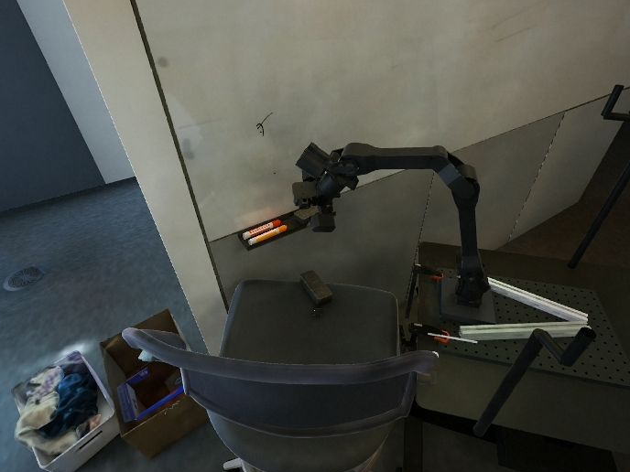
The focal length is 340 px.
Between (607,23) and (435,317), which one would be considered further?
(607,23)

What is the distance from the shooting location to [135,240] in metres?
2.43

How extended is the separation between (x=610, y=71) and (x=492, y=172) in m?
0.87

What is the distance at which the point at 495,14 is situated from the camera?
1092 mm

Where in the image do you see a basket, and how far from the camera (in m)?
[60,413], 1.351 m

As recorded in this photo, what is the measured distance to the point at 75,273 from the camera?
7.202ft

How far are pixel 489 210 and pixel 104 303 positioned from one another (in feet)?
7.44

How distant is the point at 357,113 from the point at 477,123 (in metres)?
0.65

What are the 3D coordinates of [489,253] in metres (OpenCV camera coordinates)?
(0.603, 0.061, 1.154)

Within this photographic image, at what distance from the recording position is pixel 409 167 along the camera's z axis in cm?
73.1

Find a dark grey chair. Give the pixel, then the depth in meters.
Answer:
[327, 420], 0.585 meters

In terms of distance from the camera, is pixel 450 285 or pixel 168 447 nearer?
pixel 450 285

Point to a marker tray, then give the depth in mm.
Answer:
[290,227], 1057 mm

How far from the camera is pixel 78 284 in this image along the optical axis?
83.26 inches

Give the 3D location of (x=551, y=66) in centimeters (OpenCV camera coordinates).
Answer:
(101.9, -73.1, 142.5)

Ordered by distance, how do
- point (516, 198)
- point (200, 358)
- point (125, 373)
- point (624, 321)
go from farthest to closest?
point (516, 198)
point (125, 373)
point (624, 321)
point (200, 358)

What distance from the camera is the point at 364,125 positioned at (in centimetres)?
105.9

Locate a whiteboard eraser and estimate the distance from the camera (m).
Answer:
(314, 284), 1.027 m

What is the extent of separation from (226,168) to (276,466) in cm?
70.5

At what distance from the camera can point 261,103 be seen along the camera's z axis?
0.84 meters

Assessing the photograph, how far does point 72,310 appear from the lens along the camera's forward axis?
77.29 inches
